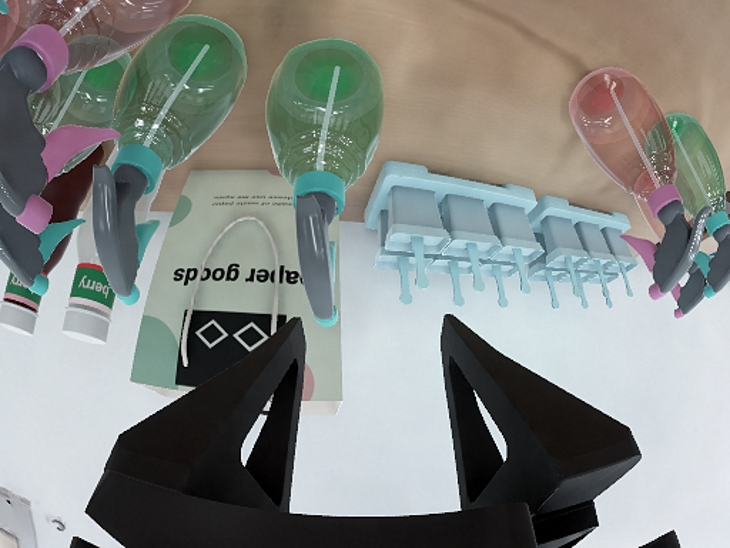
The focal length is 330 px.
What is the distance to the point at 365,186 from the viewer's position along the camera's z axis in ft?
1.230

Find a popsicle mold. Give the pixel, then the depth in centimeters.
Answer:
[465, 247], 35.6 centimeters

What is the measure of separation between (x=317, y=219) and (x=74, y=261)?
0.444 metres

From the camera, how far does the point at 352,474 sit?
32.3cm

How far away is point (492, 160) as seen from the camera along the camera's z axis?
0.332 m

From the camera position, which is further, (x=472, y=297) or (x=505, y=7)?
(x=472, y=297)

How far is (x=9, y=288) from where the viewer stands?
16.7cm

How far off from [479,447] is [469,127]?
0.952 feet

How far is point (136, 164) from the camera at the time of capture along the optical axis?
13.6 cm

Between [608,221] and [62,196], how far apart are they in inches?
26.75

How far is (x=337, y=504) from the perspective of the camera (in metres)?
0.305

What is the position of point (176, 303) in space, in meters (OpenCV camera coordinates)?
(-0.152, 0.024, 0.236)

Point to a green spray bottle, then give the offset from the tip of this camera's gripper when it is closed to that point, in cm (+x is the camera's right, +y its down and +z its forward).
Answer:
(317, 122), offset (-2.9, -10.4, 5.4)

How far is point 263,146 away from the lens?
0.307 meters

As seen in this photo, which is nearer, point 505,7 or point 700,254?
point 505,7

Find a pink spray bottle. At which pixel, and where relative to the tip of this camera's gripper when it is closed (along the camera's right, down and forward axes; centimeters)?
(618, 141), offset (19.4, -12.2, 7.3)

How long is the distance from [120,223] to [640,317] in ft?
2.601

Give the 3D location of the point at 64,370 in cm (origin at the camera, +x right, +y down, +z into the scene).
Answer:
(-38.7, 12.4, 28.9)

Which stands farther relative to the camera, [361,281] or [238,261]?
[361,281]

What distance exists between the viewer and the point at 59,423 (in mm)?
259
